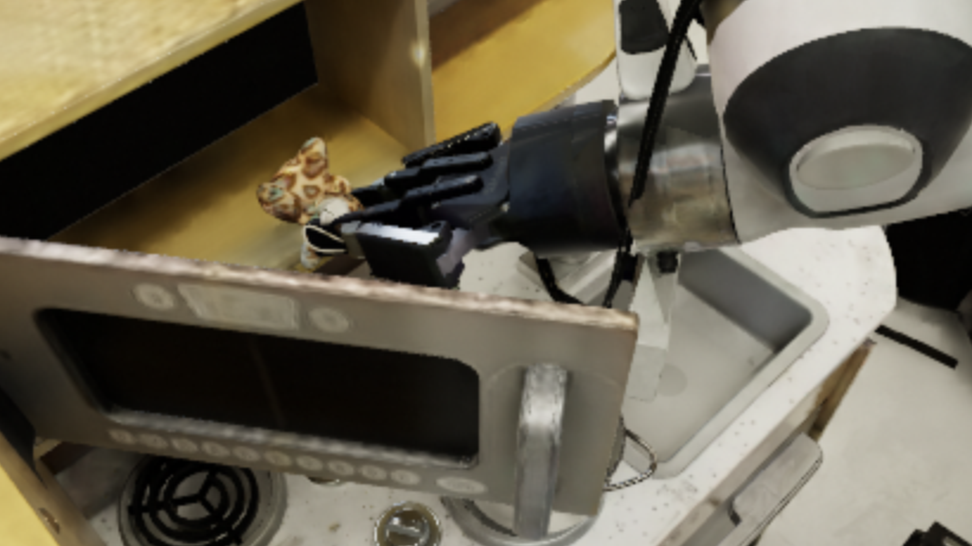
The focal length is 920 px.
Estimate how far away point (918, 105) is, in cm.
29.8
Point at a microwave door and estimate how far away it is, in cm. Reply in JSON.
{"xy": [465, 409], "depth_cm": 41.8}
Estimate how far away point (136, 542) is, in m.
0.717
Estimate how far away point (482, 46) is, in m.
0.694
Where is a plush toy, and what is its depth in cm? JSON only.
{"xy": [309, 181], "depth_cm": 51.1}
